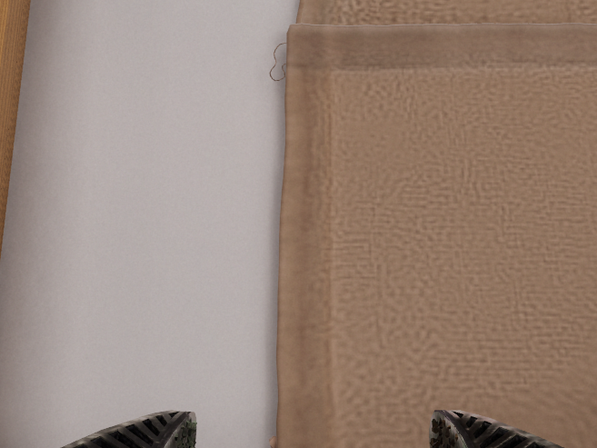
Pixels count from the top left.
viewer distance to pixel (52, 292) ... 0.287 m
pixel (582, 60) distance from lens ... 0.338 m
3D distance between pixel (254, 430) and pixel (208, 363) ... 0.022 m
pixel (433, 388) to pixel (52, 292) straight line ... 0.104 m
pixel (410, 243) to pixel (582, 60) dist ... 0.092 m
